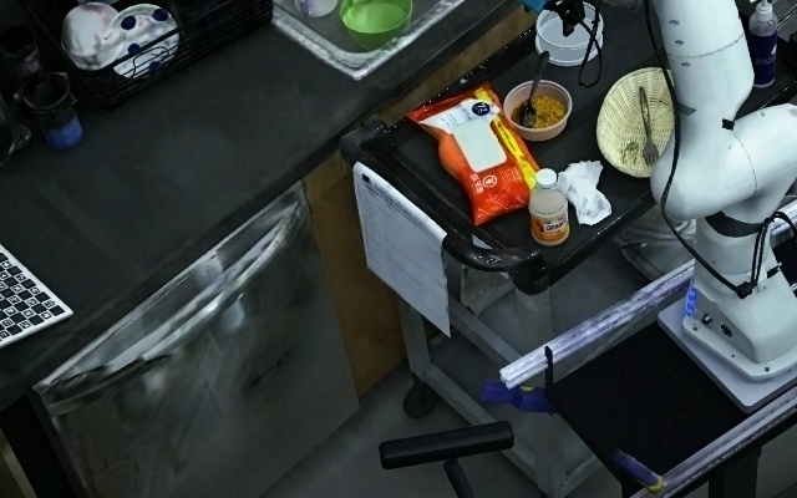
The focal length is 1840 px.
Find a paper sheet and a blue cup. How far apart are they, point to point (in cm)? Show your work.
Paper sheet: at (389, 233), depth ≈ 306.9 cm
Blue cup: at (45, 100), depth ≈ 321.0 cm
Difference in the image plane ≈ 64.3 cm
Depth difference = 321.0 - 306.9 = 14.1 cm
Straight-line distance = √(difference in the image plane² + depth difference²) = √(64.3² + 14.1²) = 65.8 cm
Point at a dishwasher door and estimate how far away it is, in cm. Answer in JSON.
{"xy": [192, 359], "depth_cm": 320.8}
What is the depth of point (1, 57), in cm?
338.5
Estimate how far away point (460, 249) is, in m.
2.90
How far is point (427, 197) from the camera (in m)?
3.12
